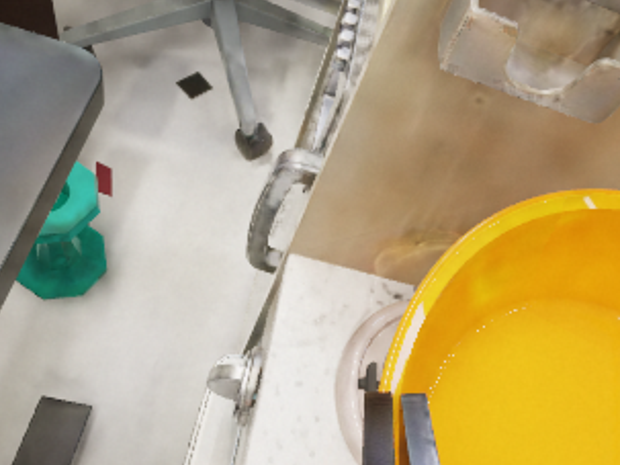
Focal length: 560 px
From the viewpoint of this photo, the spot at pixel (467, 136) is 10.5 in away.
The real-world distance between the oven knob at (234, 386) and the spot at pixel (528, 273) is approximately 9.9 in.
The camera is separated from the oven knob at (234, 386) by 15.0 in.
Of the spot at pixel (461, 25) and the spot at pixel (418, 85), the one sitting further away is the spot at pixel (418, 85).
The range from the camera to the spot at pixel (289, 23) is 46.4 in.
